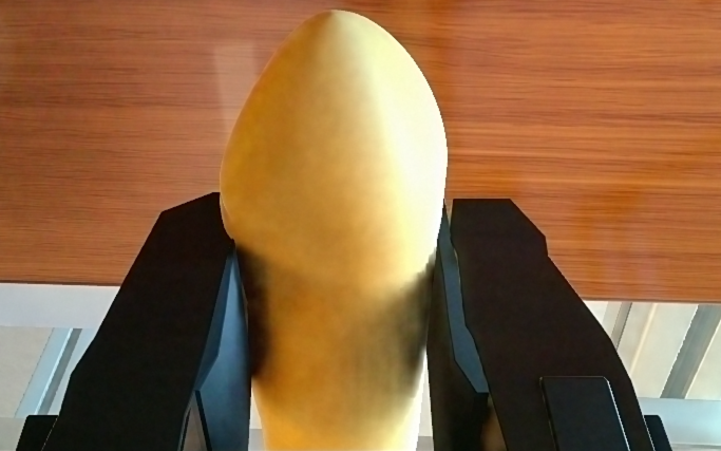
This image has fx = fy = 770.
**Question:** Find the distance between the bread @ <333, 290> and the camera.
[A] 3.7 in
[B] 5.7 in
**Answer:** [A] 3.7 in

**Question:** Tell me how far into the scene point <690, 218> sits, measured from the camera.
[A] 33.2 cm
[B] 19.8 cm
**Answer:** [B] 19.8 cm

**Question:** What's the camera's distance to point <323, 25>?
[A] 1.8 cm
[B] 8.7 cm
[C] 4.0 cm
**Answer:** [B] 8.7 cm

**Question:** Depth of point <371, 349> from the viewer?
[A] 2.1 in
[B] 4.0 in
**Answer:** [B] 4.0 in

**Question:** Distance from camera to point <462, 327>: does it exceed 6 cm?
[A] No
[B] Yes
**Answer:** [B] Yes

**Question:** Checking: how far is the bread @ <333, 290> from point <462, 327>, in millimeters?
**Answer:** 17 mm

